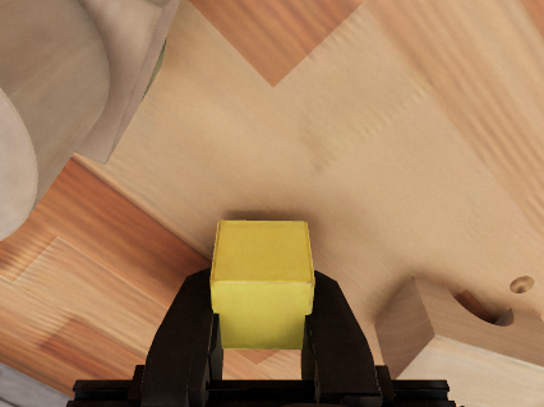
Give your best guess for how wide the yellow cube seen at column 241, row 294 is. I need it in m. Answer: 0.028 m
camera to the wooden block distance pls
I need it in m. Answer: 0.157 m
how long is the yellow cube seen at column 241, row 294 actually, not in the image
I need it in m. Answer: 0.040 m
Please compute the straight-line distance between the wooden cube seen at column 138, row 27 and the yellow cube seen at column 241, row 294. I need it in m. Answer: 0.078 m
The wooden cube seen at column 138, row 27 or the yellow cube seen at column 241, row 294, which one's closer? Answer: The wooden cube
